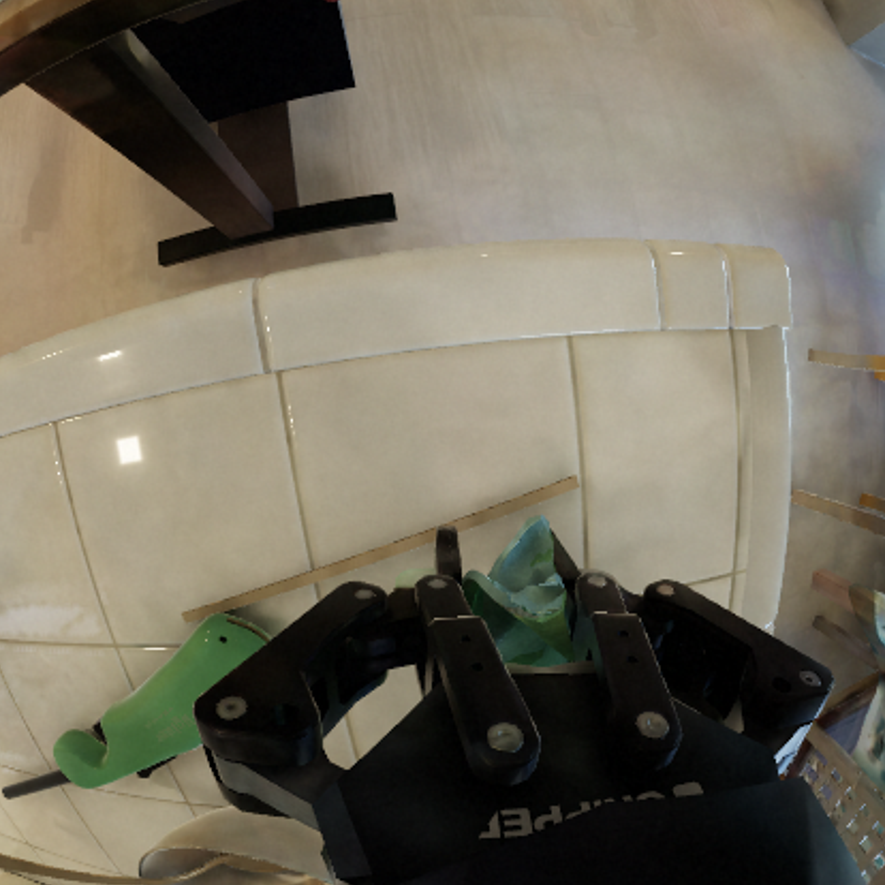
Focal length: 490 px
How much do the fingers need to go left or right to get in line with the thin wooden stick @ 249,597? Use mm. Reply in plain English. Taken left-right from the claw, the thin wooden stick @ 249,597 is located 97 millimeters left.
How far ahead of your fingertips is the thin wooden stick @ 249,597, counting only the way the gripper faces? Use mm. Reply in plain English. The thin wooden stick @ 249,597 lies ahead of the gripper tips, along the gripper axis, by 14 millimeters.
